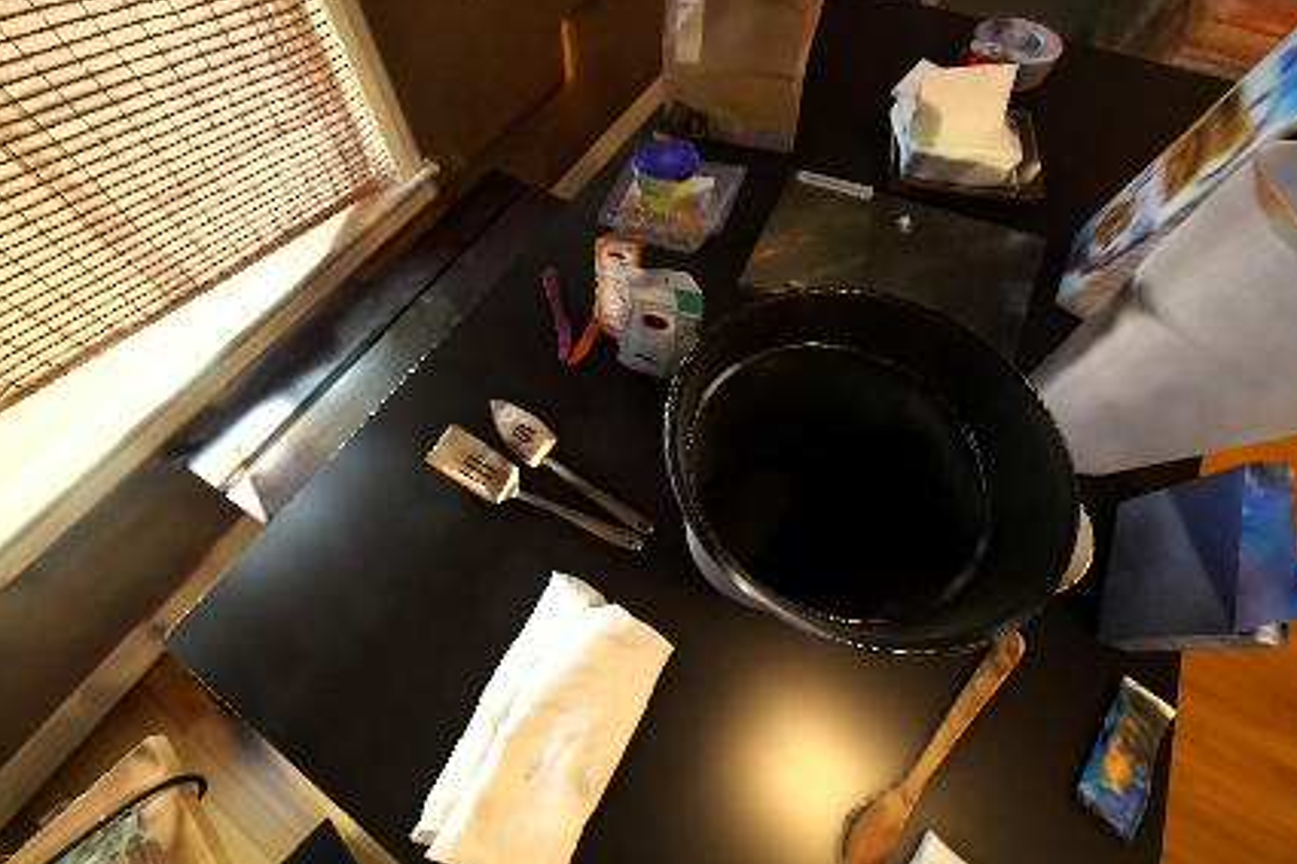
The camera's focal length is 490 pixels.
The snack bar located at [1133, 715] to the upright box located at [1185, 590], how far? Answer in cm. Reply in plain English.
Roughly 13.4 cm.
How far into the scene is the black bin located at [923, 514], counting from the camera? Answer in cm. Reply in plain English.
44.0 cm from the camera.
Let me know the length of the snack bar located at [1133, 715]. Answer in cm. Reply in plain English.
Somewhere around 13.3 cm.
